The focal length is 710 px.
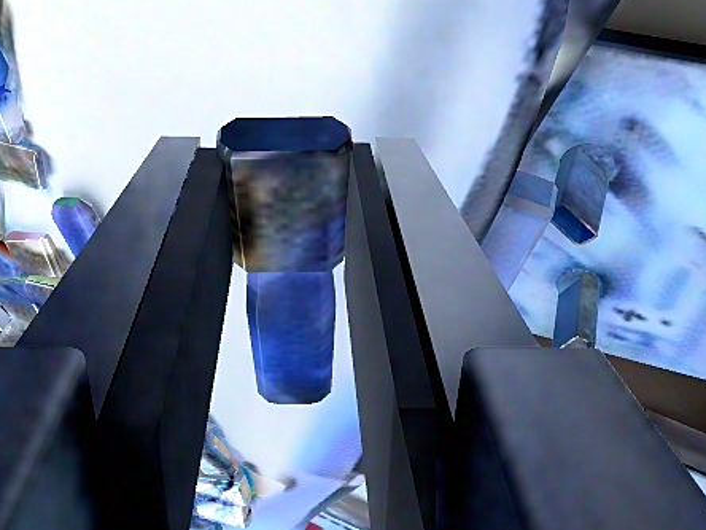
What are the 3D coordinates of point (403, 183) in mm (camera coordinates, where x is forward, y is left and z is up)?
(64, -4, 7)

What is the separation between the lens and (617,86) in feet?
0.829

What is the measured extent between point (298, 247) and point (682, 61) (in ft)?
0.690

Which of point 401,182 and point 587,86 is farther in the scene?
point 587,86

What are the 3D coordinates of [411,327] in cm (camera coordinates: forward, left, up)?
(4.3, -0.3, -0.4)

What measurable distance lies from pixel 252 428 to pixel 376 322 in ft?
0.603

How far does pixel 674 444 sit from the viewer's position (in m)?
0.375

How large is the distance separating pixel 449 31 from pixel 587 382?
3.62 inches

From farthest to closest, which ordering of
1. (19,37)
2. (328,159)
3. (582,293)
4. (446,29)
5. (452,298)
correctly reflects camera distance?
1. (582,293)
2. (19,37)
3. (446,29)
4. (328,159)
5. (452,298)

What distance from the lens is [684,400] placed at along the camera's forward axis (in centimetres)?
37.5

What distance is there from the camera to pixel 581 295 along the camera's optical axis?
0.305m

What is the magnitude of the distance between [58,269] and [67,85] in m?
0.061

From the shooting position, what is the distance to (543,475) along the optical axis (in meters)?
0.027

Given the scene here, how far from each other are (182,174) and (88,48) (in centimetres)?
8.7

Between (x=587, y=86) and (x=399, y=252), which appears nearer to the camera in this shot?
(x=399, y=252)

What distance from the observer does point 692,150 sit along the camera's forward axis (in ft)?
0.858

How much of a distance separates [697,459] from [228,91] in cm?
33.7

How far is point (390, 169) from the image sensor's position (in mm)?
67

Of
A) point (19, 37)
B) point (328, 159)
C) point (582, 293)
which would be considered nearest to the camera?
point (328, 159)

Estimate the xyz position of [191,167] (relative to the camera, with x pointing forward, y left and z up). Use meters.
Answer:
(0.066, 0.015, 0.009)

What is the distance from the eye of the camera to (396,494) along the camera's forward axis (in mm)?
39

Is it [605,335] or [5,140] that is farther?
[605,335]

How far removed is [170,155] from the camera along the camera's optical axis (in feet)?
0.222
